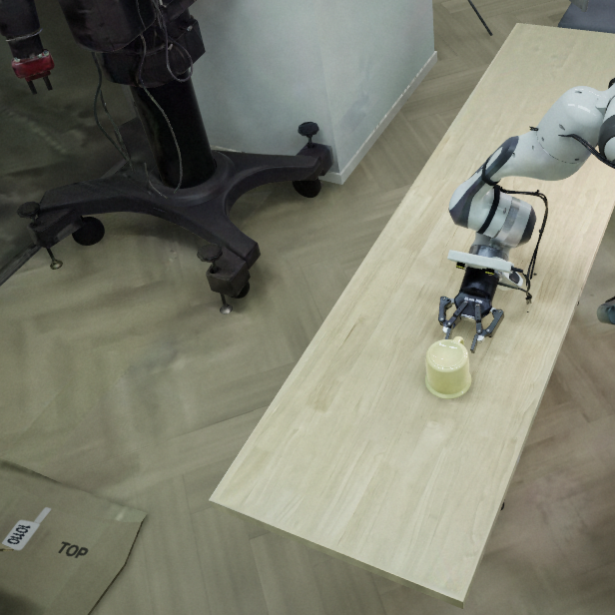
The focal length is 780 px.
Query: Verify: width of the yellow cup > 0.04m? Return a boolean.
Result: True
Query: real length of the yellow cup?
Result: I'd put the yellow cup at 0.12m.
Query: What's the depth to the yellow cup?
Result: It's about 1.55m away.
